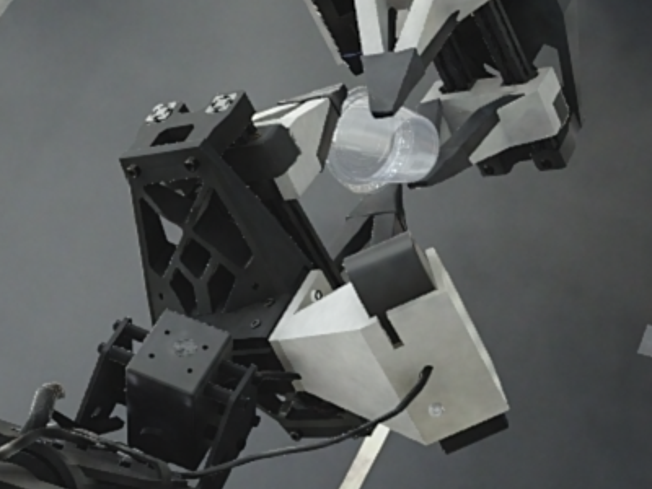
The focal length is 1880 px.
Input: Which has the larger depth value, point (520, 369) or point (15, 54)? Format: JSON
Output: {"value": "point (15, 54)"}
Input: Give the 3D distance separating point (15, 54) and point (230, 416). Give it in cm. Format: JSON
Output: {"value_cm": 49.2}
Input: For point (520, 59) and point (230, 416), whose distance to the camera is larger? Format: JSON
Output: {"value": "point (520, 59)"}
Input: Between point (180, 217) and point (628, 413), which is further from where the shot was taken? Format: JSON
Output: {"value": "point (628, 413)"}
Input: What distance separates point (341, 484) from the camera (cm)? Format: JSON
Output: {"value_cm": 90.0}
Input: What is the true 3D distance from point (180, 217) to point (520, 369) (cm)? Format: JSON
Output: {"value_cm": 28.9}
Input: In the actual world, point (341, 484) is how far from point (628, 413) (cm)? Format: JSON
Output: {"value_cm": 14.6}
